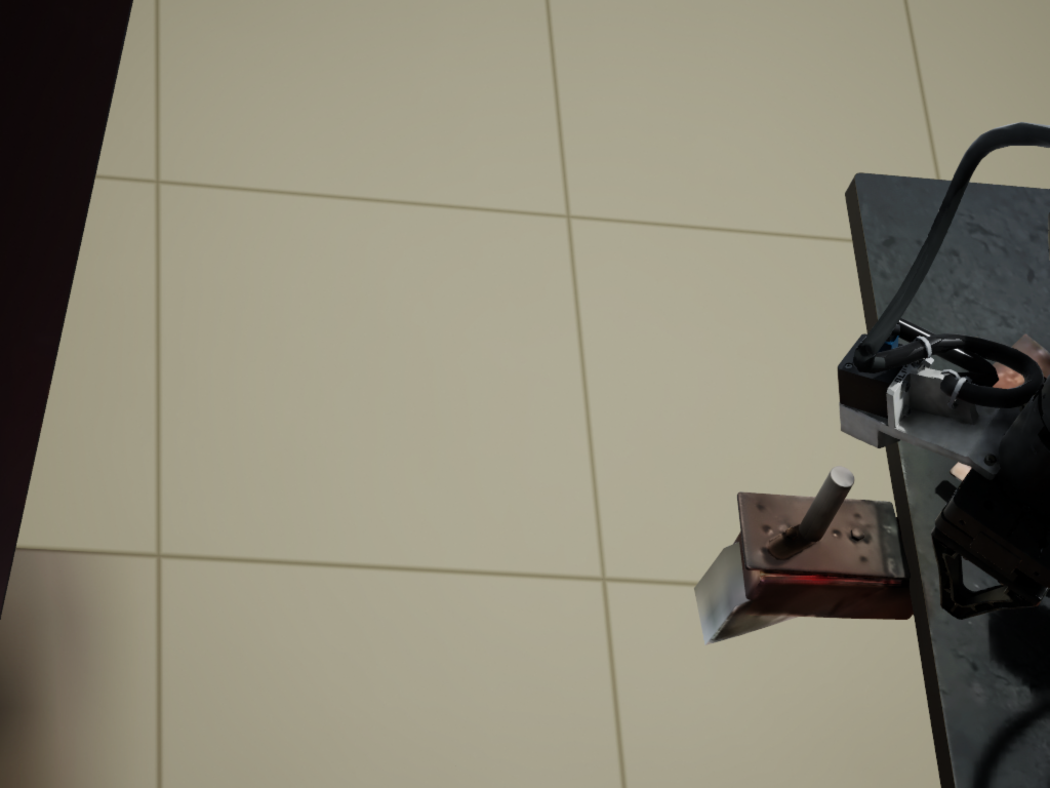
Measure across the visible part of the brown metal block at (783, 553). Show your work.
Real size ≈ 11.0 cm
Edge pixels: (712, 563), (902, 538)
Size in pixels = √((902 − 712)² + (563 − 538)²) = 192 px
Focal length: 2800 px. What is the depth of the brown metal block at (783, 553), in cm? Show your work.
Distance = focal length × real size ÷ size in pixels = 2800 × 11.0 ÷ 192 = 160.4 cm
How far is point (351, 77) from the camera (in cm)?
277.9
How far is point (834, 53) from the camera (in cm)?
295.2
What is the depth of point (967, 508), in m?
1.345
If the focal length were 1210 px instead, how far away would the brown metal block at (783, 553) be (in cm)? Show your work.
Distance = focal length × real size ÷ size in pixels = 1210 × 11.0 ÷ 192 = 69.3 cm
